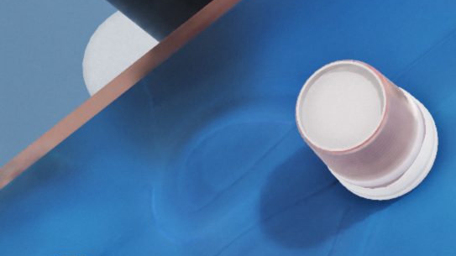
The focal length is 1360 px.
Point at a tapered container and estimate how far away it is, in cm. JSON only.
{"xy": [368, 149], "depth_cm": 66.9}
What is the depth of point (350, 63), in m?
0.683
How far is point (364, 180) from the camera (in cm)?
69.9
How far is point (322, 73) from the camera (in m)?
0.690
